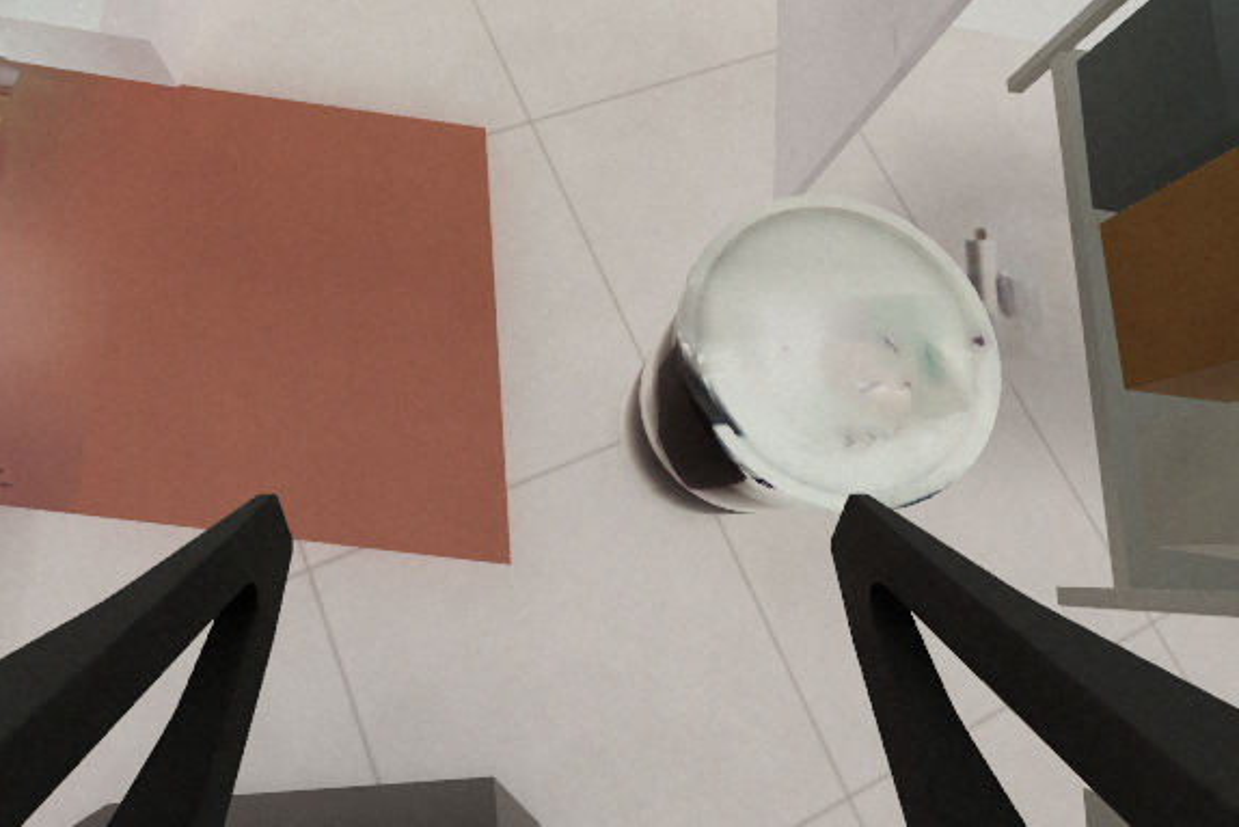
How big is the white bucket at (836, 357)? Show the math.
Actual size ~ 33.3 cm
Edges: (806, 194), (812, 509)
Apparent size = sqrt((812 - 806)**2 + (509 - 194)**2) = 315 px
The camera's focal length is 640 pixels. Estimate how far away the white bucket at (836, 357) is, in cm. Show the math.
Distance = focal length * actual size / apparent size = 640 * 33.3 / 315 = 67.7 cm
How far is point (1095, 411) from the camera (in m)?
1.033
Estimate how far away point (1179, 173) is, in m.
1.006
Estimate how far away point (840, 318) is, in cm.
66.6
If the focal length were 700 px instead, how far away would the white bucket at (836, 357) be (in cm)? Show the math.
Distance = focal length * actual size / apparent size = 700 * 33.3 / 315 = 74.0 cm
